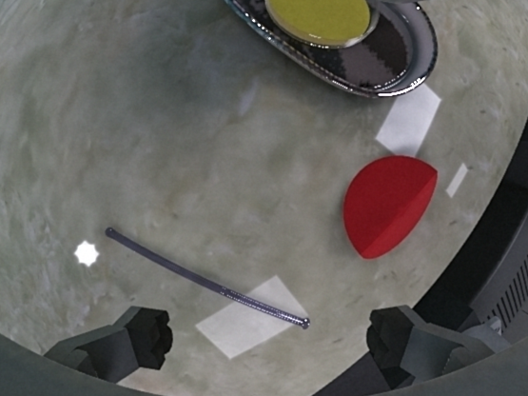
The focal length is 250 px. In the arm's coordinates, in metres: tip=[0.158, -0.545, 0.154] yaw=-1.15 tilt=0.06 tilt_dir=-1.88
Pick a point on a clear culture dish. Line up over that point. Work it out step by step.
Clear culture dish: at (374, 21)
Going straight down, the gripper lands at: (262, 249)
Error right in the image: about 0.080 m
Error up in the image: about 0.171 m
Image right, in the arm's axes = (cos(yaw), sin(yaw)) = (cos(-1.15), sin(-1.15)) = (0.408, -0.913)
Image up, in the arm's axes = (-sin(yaw), cos(yaw)) = (0.913, 0.408)
Move = error right * image right + error up * image up = 0.080 * (0.408, -0.913) + 0.171 * (0.913, 0.408) = (0.189, -0.003) m
Target = tip + move = (0.158, -0.545) + (0.189, -0.003) = (0.347, -0.548) m
Distance to move = sqrt(0.189^2 + (-0.003)^2) = 0.189 m
Lined up already (within 0.02 m)? 0.189 >= 0.02, so no
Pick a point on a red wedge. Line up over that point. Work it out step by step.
Red wedge: at (391, 206)
Going straight down, the gripper lands at: (262, 249)
Error right in the image: about 0.085 m
Error up in the image: about 0.034 m
Image right, in the arm's axes = (cos(yaw), sin(yaw)) = (cos(-1.15), sin(-1.15)) = (0.408, -0.913)
Image up, in the arm's axes = (-sin(yaw), cos(yaw)) = (0.913, 0.408)
Move = error right * image right + error up * image up = 0.085 * (0.408, -0.913) + 0.034 * (0.913, 0.408) = (0.066, -0.064) m
Target = tip + move = (0.158, -0.545) + (0.066, -0.064) = (0.224, -0.609) m
Distance to move = sqrt(0.066^2 + (-0.064)^2) = 0.092 m
Lined up already (within 0.02 m)? 0.092 >= 0.02, so no
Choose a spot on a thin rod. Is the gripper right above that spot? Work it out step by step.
Thin rod: at (180, 268)
Going straight down, the gripper lands at: (262, 249)
Error right in the image: about -0.059 m
Error up in the image: about -0.013 m
Image right, in the arm's axes = (cos(yaw), sin(yaw)) = (cos(-1.15), sin(-1.15)) = (0.408, -0.913)
Image up, in the arm's axes = (-sin(yaw), cos(yaw)) = (0.913, 0.408)
Move = error right * image right + error up * image up = -0.059 * (0.408, -0.913) + (-0.013) * (0.913, 0.408) = (-0.036, 0.049) m
Target = tip + move = (0.158, -0.545) + (-0.036, 0.049) = (0.122, -0.496) m
Distance to move = sqrt((-0.036)^2 + 0.049^2) = 0.061 m
Lined up (within 0.02 m)? 0.061 >= 0.02, so no
